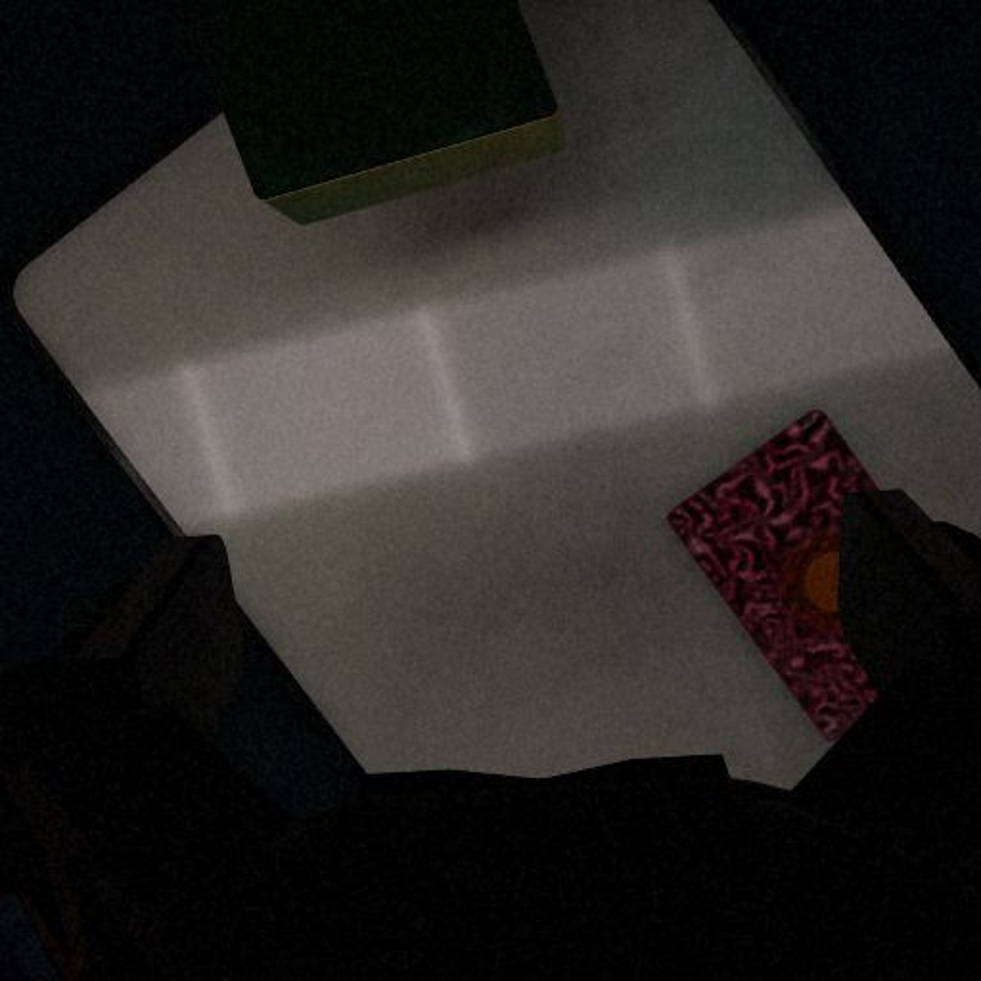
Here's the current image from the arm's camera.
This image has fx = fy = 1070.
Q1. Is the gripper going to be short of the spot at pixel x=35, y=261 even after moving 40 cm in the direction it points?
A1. nope

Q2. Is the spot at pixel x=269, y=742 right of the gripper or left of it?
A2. left

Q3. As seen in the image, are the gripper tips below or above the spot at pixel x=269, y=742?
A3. above

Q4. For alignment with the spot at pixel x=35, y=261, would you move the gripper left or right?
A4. left

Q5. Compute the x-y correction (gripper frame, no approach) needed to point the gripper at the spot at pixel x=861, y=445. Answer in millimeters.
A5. right by 103 mm and down by 36 mm

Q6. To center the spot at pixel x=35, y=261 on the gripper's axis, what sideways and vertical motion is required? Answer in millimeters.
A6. left by 148 mm and up by 15 mm

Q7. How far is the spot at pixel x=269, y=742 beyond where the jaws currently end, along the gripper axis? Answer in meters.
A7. roughly 0.149 m

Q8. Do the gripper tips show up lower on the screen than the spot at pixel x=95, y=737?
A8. nope

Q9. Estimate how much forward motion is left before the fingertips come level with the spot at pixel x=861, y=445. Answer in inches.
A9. roughly 6.5 in

